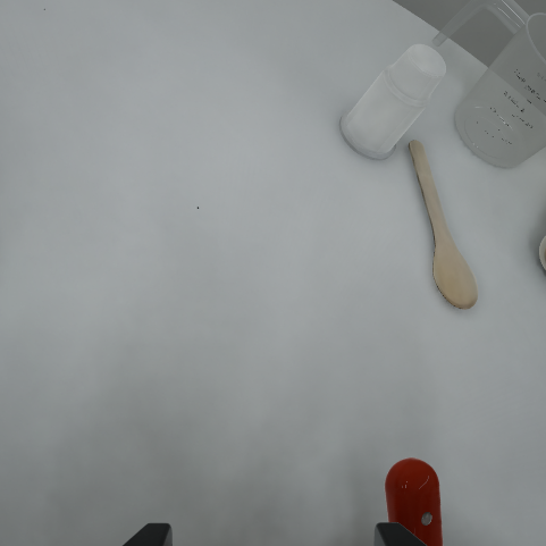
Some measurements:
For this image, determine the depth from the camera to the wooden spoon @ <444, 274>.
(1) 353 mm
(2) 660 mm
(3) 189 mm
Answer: 1
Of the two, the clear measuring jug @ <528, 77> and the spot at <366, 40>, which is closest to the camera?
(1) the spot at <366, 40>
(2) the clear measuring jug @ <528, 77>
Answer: 2
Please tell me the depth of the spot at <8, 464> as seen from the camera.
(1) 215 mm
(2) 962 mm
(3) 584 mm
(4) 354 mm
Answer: 1
